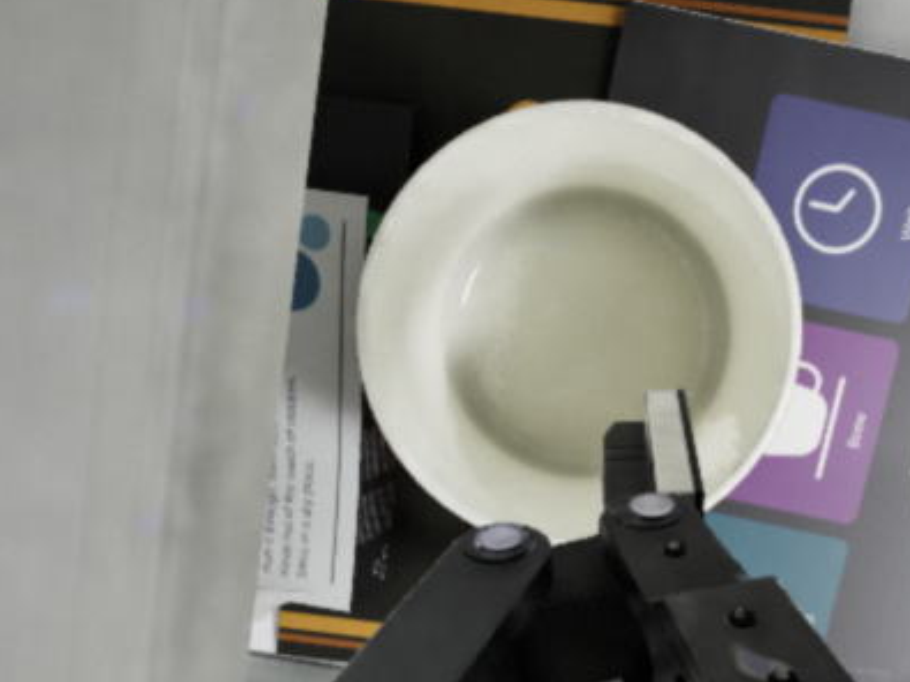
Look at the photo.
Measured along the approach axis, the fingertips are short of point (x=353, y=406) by 8.8 cm.
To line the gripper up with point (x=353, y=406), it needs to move 9.8 cm left.
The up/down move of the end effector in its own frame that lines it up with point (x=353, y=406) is 3.6 cm down.
